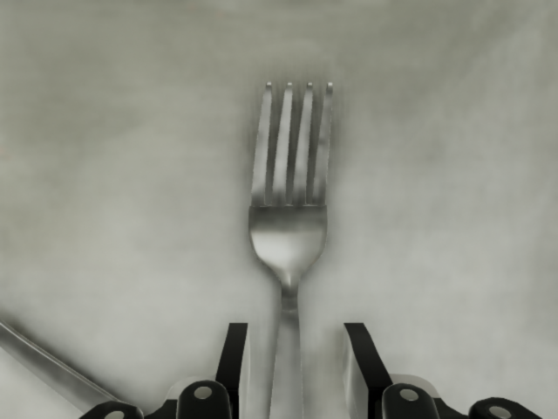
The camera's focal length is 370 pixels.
Query: Roughly how far is the fork near column 283, row 247 from pixel column 426, row 107 in the actual scene? Measure in m. Round it.
Result: Just about 0.07 meters.
Query: I'd like the distance from the camera to the fork near column 283, row 247. Measure in m. Round it.
Result: About 0.13 meters from the camera.
Query: How far is pixel column 315, row 50 from me, looking through this camera? Measure in m. Round it.
Result: Depth: 0.13 meters.
Query: Please verify whether the lens is less than 0.2 meters from pixel column 17, row 136. Return a boolean.
Result: true
Query: From this vantage point, how far off is pixel column 426, row 107? Measure in m. Round it.
Result: Roughly 0.13 meters.
Query: What's the camera's distance to pixel column 307, row 213? Measure in m. Round it.
Result: It's about 0.13 meters away.
Query: Estimate, in the real 3D scene, the distance from pixel column 71, row 162 to pixel column 315, row 50. Measure in m. Round it.
Result: My estimate is 0.09 meters.
